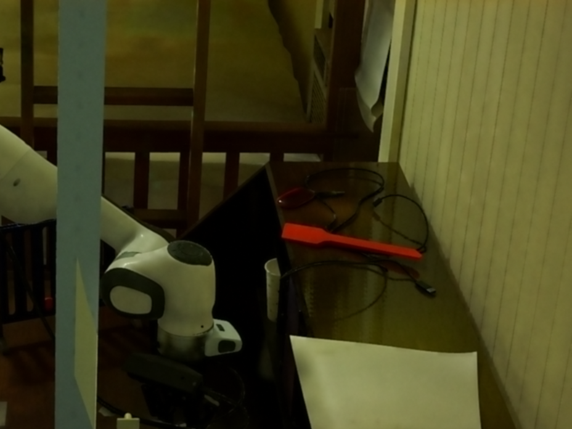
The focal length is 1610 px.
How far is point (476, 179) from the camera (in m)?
2.70
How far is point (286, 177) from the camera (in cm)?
311.2
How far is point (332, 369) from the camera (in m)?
2.48
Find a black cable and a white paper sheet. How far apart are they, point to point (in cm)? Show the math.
Black cable: pixel (426, 289), depth ≈ 271.7 cm
White paper sheet: pixel (413, 402), depth ≈ 240.8 cm
Difference across the image ≈ 18.4 cm
Depth difference = 271.7 - 240.8 = 30.9 cm
Straight-line distance = √(difference across the image² + depth difference²) = √(18.4² + 30.9²) = 36.0 cm
